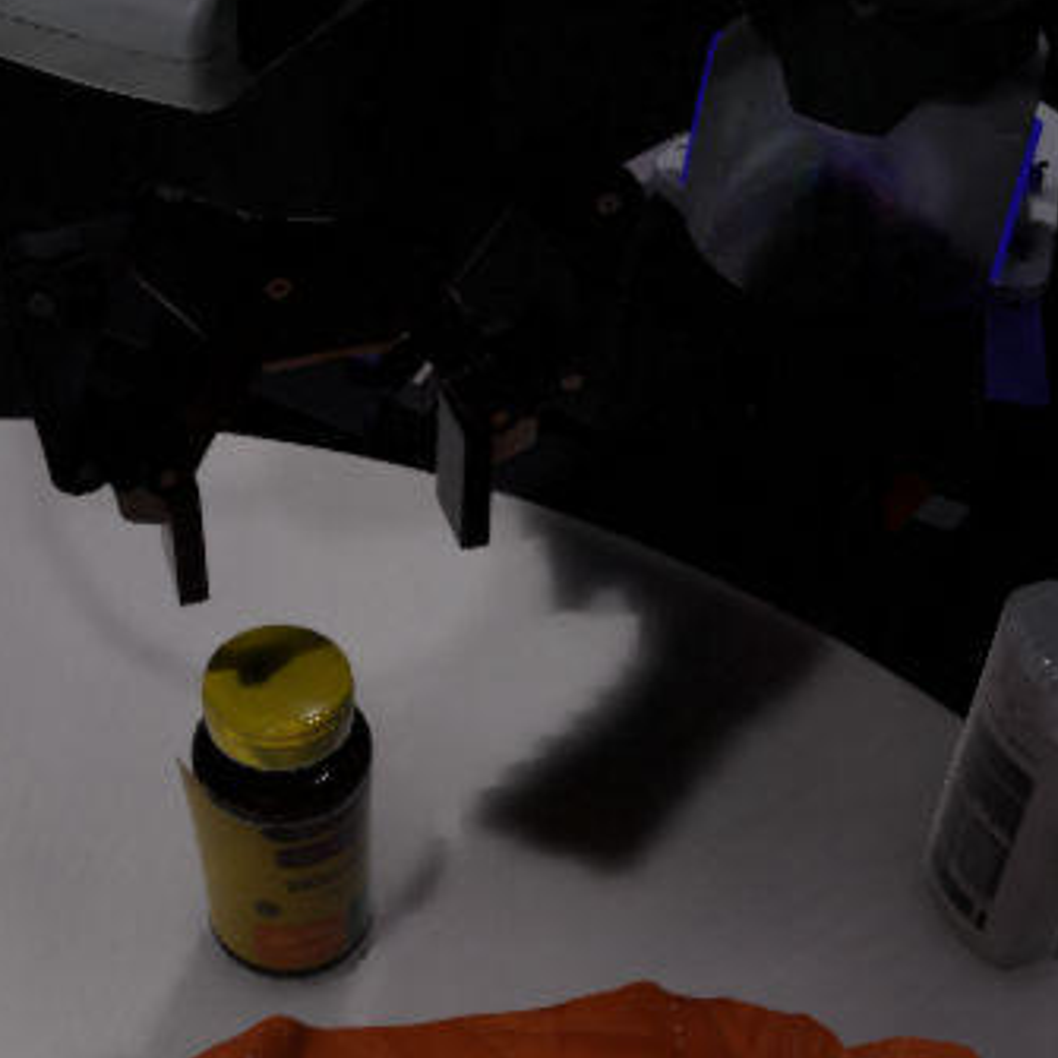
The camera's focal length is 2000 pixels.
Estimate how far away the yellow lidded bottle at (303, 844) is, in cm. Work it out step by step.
Physical span ≈ 4.9 cm
Edge pixels: (199, 851), (372, 840)
Span in the image = sqrt((372 - 199)^2 + (851 - 840)^2) = 173 px
Distance = focal length * physical span / span in the image = 2000 * 4.9 / 173 = 56.6 cm
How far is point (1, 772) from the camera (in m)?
0.646
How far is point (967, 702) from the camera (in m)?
0.792
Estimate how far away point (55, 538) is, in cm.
72.4
